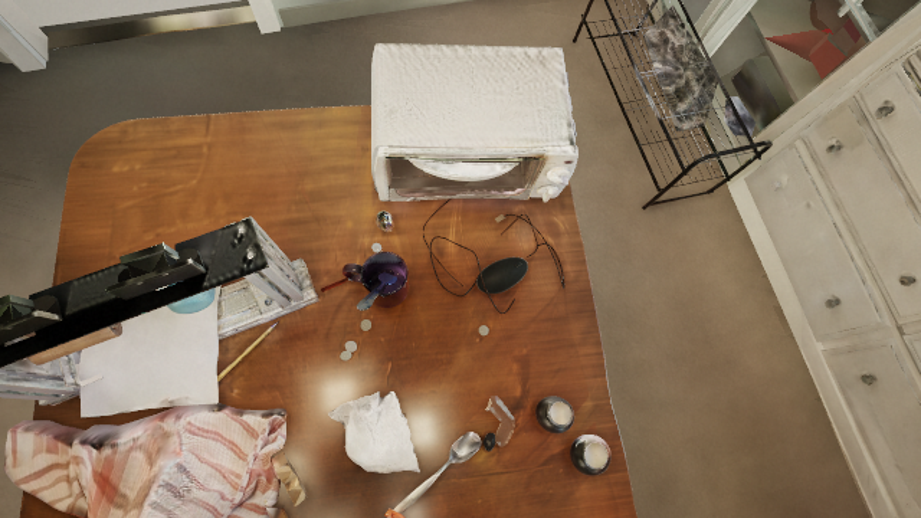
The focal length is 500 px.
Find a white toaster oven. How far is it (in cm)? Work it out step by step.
Pixel: (432, 92)
Edge pixels: (371, 122), (574, 123)
Size in the image = √((574 - 371)² + (123 - 122)²) = 203 px
True size ≈ 34.9 cm
Depth = focal length · true size / size in the image = 500 · 34.9 / 203 = 86.0 cm
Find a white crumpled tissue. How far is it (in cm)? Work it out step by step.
Pixel: (367, 422)
Edge pixels: (361, 398), (386, 473)
Size in the image = √((386 - 361)² + (473 - 398)²) = 79 px
True size ≈ 13.1 cm
Depth = focal length · true size / size in the image = 500 · 13.1 / 79 = 82.9 cm
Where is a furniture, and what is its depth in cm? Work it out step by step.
Pixel: (808, 262)
Edge pixels: (767, 161), (854, 335)
Size in the image = √((854 - 767)² + (335 - 161)²) = 195 px
True size ≈ 63.7 cm
Depth = focal length · true size / size in the image = 500 · 63.7 / 195 = 163.3 cm
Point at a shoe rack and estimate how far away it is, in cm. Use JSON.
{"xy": [692, 104], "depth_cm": 172.8}
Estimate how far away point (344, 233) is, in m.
0.98
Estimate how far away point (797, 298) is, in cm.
176.3
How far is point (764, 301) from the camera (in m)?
1.87
